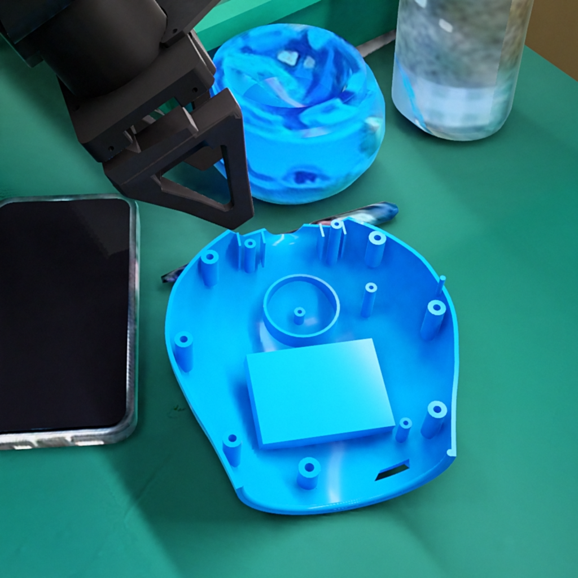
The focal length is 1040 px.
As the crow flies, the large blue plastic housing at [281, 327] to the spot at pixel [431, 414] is 10.9 centimeters.
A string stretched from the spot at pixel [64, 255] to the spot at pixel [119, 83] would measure 12.6 centimeters.
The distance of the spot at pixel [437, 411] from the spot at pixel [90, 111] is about 20.5 centimeters.
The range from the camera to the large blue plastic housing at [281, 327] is 52.9 centimeters.
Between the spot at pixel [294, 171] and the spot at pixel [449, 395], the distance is 17.0 centimeters.
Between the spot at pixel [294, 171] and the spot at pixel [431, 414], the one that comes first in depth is the spot at pixel [431, 414].
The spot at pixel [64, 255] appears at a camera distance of 55.6 centimeters.
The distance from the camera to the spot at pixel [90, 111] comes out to 46.6 centimeters.
